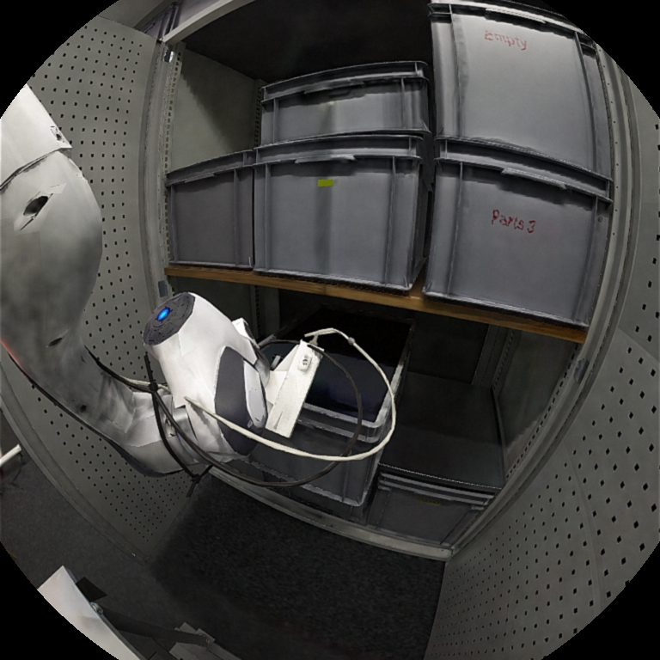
the large grey bin at [486, 100] distance from viewpoint: 0.32 m
pixel [609, 432] distance from viewpoint: 0.25 m
pixel [291, 353] distance from viewpoint: 0.38 m
pixel [552, 342] distance from viewpoint: 0.61 m
pixel [395, 447] distance from viewpoint: 0.81 m
pixel [277, 233] distance from viewpoint: 0.60 m
